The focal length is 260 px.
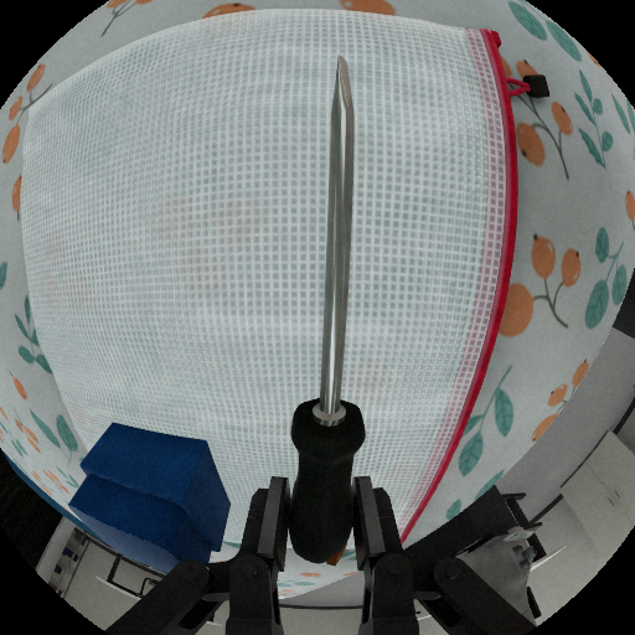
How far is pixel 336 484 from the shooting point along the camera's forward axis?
2.88 inches

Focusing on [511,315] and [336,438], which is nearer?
[336,438]

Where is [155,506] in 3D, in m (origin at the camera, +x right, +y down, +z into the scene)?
(-0.065, 0.075, 0.071)

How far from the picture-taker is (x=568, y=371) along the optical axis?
0.12 meters

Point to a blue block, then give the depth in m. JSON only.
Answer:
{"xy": [138, 506], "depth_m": 0.068}

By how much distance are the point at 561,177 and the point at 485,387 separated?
0.12 metres

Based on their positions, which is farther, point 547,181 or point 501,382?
point 501,382

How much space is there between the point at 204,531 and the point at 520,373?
183 millimetres

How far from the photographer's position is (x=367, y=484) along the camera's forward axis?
0.09 meters

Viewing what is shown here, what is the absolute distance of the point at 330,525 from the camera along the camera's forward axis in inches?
2.98

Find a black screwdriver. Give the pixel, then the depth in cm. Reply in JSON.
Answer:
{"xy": [315, 512], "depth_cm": 7.5}

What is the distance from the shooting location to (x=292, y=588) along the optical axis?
243 millimetres

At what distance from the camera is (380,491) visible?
8.7 cm

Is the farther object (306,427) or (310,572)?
(310,572)

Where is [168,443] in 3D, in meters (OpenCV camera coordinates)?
(-0.073, 0.061, 0.103)

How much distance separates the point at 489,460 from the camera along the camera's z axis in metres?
0.14

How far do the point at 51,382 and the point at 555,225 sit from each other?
316 mm

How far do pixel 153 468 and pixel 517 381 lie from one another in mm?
191

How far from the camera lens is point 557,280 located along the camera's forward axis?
0.10 metres
